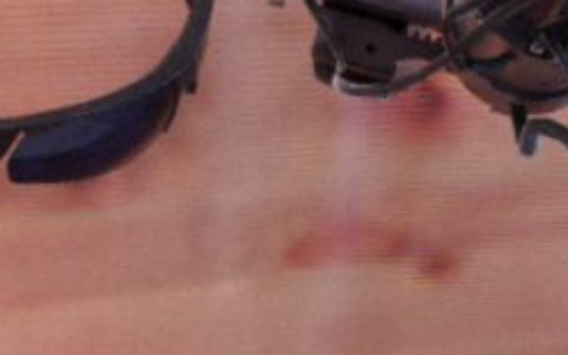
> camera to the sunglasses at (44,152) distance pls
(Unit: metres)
1.74
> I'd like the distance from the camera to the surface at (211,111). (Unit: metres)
1.80
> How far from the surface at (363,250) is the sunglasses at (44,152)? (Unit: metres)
0.12
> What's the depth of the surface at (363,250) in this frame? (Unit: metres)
1.75
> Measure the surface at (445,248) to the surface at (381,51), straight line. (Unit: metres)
0.20
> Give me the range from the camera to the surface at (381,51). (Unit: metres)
1.57
